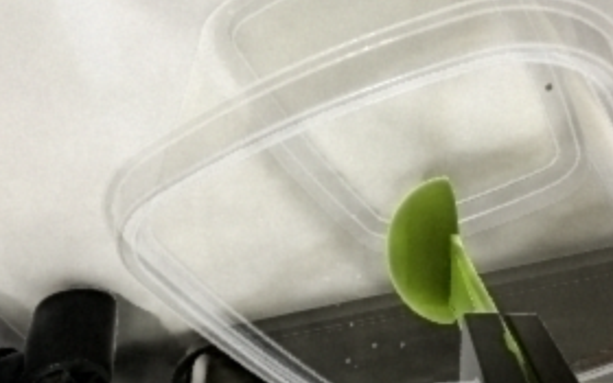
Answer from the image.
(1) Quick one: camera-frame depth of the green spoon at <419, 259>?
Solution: 216 mm.
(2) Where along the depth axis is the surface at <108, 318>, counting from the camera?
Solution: 296 mm.
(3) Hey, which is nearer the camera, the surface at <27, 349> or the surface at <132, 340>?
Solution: The surface at <27, 349>.
